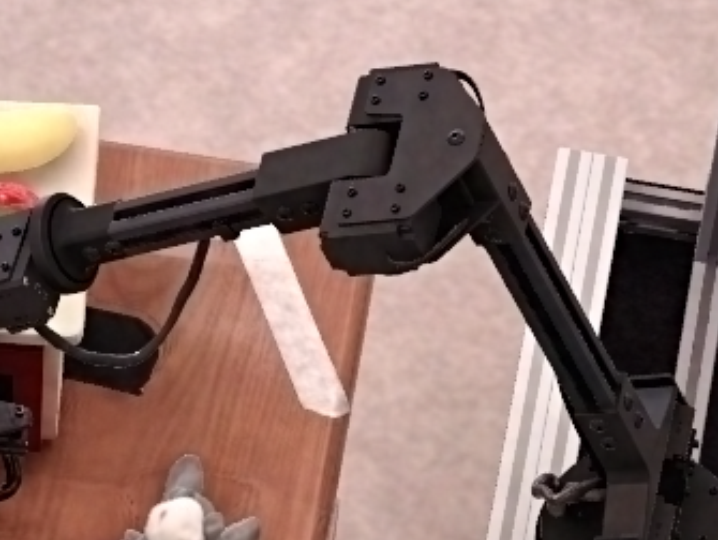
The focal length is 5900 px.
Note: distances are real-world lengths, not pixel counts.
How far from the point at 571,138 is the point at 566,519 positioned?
116.4 centimetres

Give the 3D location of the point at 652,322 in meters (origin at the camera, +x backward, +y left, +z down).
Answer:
(-3.144, -0.157, 0.028)

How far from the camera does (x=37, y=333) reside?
2.941m

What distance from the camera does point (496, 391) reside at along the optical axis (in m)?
3.900

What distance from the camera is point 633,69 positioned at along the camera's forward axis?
408.1 centimetres

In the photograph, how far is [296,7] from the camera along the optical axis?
4.094 meters

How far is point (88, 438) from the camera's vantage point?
302.9cm

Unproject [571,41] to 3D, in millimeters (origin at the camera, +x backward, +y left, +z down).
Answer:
(-4093, -147, -158)

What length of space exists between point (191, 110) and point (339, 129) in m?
0.102

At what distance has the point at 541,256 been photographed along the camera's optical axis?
2.747 m

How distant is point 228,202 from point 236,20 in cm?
135.0

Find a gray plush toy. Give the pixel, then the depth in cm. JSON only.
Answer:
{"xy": [178, 536], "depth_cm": 294.9}

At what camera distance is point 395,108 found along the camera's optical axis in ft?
8.888

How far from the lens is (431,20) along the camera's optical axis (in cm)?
409.6

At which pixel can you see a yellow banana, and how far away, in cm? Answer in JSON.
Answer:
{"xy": [18, 136], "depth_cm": 298.0}
